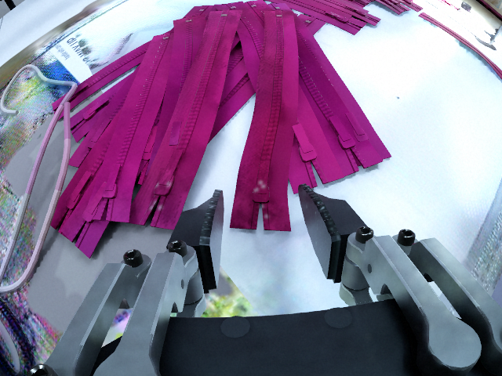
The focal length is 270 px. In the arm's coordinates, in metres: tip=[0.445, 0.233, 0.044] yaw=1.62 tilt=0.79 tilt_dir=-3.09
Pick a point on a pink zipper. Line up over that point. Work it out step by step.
Pink zipper: pixel (263, 160)
Spot straight below the gripper: (260, 206)
Gap right in the image ≈ 0.004 m
Gap up in the image ≈ 0.028 m
Image right, in the arm's axes = (cos(yaw), sin(yaw)) = (cos(1.62), sin(1.62)) = (-0.049, 0.999)
Image up, in the arm's axes = (-sin(yaw), cos(yaw)) = (-0.999, -0.049)
Move = gap right × image right + gap up × image up = 0.004 × (-0.049, 0.999) + 0.028 × (-0.999, -0.049) = (-0.028, 0.003) m
Goal = tip + move = (0.445, 0.233) + (-0.028, 0.003) = (0.417, 0.236) m
Length of the move = √((-0.028)² + 0.003²) = 0.028 m
Lined up before the move (within 0.02 m)? 0.028 ≥ 0.02, so no
